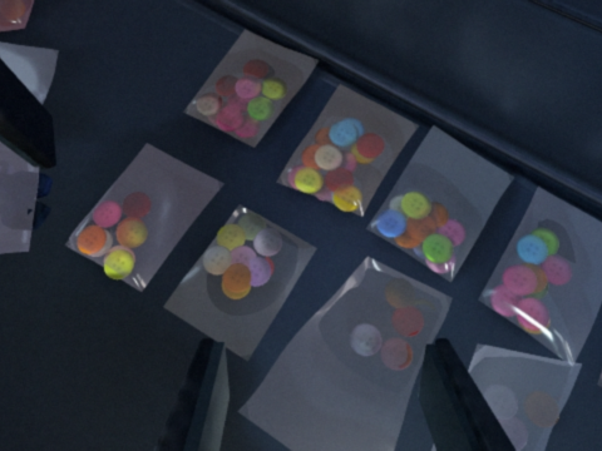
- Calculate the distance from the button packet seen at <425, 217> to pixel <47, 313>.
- 19.6 cm
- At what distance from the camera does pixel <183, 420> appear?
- 9.1 cm
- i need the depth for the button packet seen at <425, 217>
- 20.7 cm
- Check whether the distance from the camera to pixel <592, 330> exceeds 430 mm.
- no
